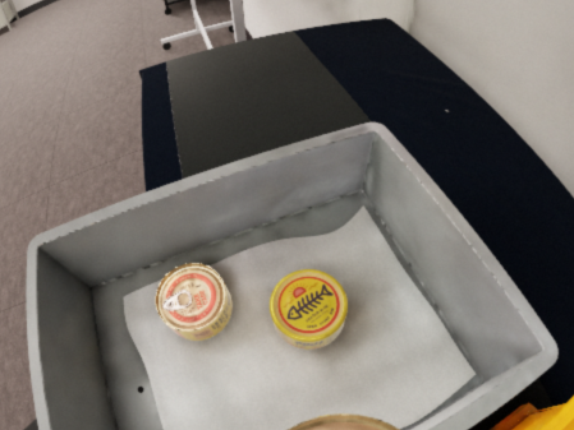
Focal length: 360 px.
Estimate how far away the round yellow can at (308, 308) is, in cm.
35.1
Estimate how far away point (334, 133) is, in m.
0.364
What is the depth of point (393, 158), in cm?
35.5
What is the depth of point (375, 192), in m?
0.420
